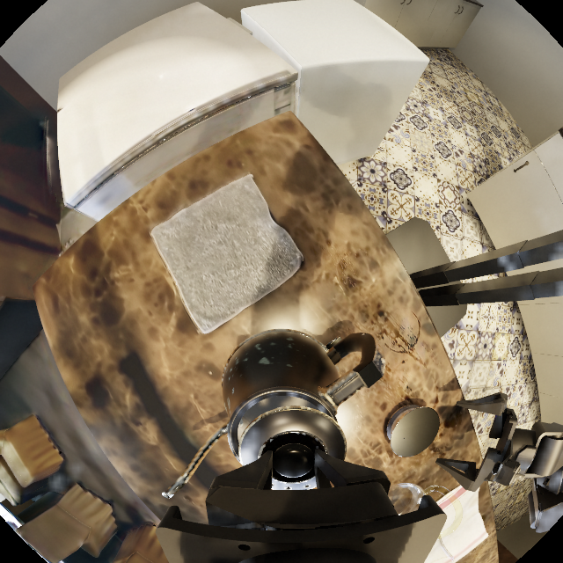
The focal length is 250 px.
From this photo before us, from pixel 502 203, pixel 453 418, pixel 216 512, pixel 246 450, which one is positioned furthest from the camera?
pixel 502 203

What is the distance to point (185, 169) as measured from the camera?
0.38 metres

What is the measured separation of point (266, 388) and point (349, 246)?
0.832 ft

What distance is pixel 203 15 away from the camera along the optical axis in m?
0.63

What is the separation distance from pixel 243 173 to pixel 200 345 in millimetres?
274

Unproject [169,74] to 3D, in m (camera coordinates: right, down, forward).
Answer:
(-0.372, -0.686, 0.576)

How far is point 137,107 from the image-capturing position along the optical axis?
22.05 inches

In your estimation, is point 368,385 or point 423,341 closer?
point 368,385

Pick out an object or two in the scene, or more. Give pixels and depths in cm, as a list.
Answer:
- black kettle (282, 357): 24.7 cm
- white box (122, 108): 56.1 cm

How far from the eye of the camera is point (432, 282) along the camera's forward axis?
2.848ft

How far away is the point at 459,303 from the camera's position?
75.5cm

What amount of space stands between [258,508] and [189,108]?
2.592 ft

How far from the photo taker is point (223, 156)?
14.96 inches

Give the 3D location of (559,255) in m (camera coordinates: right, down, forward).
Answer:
(0.605, -0.057, 0.304)

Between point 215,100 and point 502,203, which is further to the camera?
point 502,203

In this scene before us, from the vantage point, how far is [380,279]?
36.2 cm

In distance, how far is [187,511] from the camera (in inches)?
12.30

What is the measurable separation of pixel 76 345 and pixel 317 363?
0.42 m
